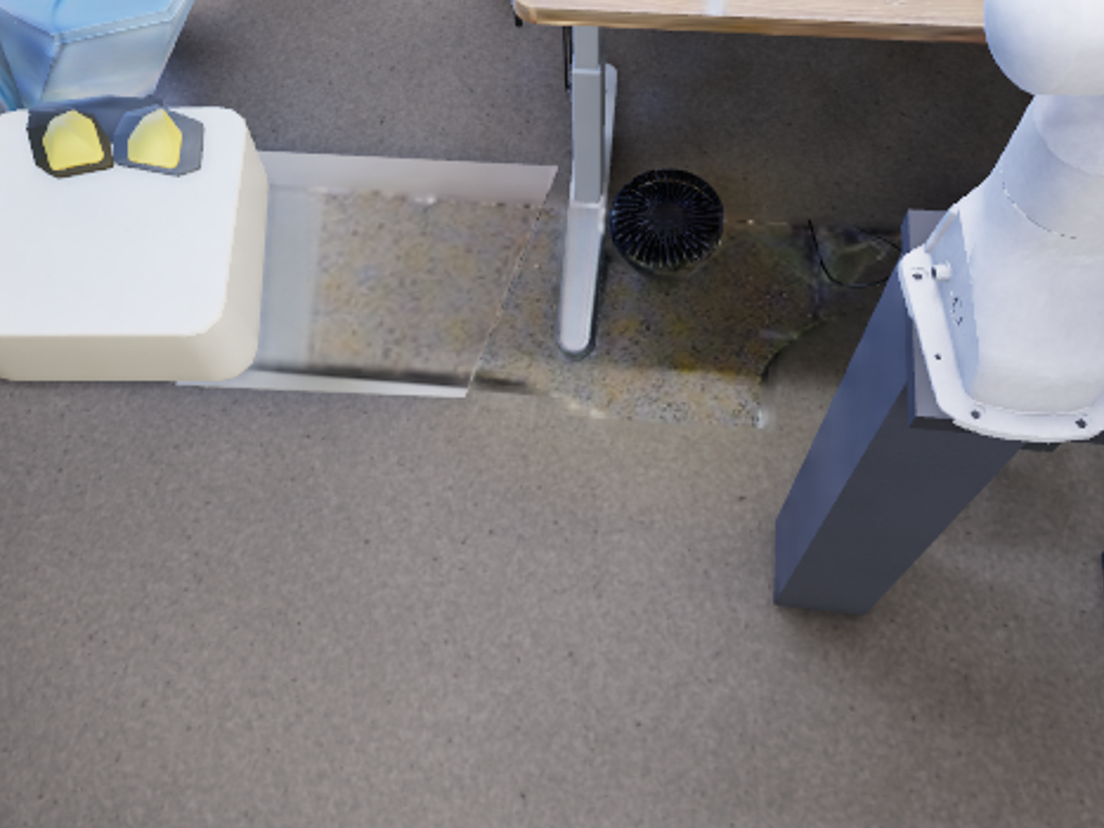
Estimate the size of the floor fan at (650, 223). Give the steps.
Actual size ≈ 20.7 cm
Endpoints: (610, 223), (725, 223)
Size in pixels = 725 − 610 = 115 px
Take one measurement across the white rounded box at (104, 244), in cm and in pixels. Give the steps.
Actual size ≈ 54.8 cm
Endpoints: (95, 380), (114, 94)
Size in pixels = √((114 − 95)² + (380 − 94)²) = 287 px
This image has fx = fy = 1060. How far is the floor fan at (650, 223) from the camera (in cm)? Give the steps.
Depth = focal length × actual size / size in pixels = 1060 × 20.7 / 115 = 190.8 cm
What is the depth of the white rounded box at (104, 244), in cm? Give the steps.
Depth = focal length × actual size / size in pixels = 1060 × 54.8 / 287 = 202.4 cm
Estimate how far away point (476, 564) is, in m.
1.763
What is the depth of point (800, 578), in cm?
154.0
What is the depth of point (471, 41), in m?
2.266
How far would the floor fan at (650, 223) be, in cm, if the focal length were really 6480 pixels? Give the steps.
Depth = focal length × actual size / size in pixels = 6480 × 20.7 / 115 = 1166.4 cm
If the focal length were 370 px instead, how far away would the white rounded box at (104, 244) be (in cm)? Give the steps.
Depth = focal length × actual size / size in pixels = 370 × 54.8 / 287 = 70.6 cm
